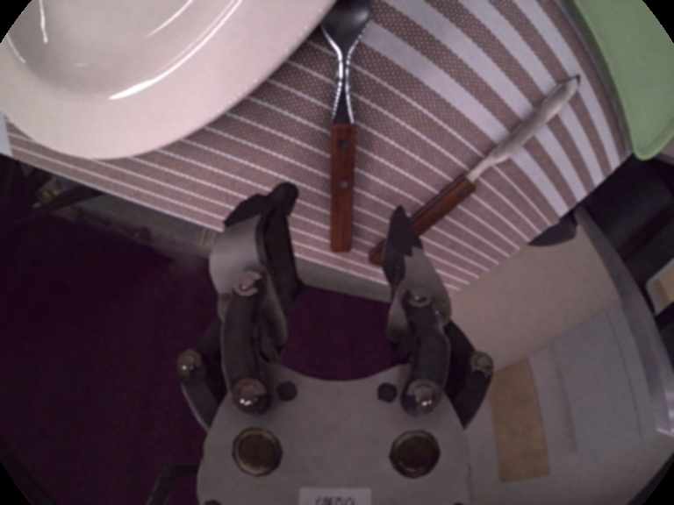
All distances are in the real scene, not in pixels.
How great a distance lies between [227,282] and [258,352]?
1.18 inches

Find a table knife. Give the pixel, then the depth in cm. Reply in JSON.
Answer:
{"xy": [435, 208], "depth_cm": 16.5}

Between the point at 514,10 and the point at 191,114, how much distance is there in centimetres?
15.5

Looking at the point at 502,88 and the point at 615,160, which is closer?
the point at 502,88

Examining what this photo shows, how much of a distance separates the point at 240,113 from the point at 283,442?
141 mm

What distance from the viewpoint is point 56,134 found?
0.251 feet

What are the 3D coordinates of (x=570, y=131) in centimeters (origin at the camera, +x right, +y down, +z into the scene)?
(15.3, -7.9, 12.1)

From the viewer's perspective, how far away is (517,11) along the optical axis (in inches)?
2.88

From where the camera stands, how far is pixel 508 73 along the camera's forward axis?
10.1 centimetres

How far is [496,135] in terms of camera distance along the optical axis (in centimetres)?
13.1

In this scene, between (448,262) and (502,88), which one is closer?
(502,88)

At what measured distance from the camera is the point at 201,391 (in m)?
0.067

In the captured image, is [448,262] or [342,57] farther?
[448,262]

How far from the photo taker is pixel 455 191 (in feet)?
0.506

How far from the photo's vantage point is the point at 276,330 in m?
0.098

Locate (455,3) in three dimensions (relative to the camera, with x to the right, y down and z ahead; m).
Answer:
(0.053, -0.111, 0.077)

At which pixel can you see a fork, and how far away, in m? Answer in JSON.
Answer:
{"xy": [334, 25], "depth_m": 0.088}

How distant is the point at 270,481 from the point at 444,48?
0.171 m

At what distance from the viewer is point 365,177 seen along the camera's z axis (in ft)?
0.520
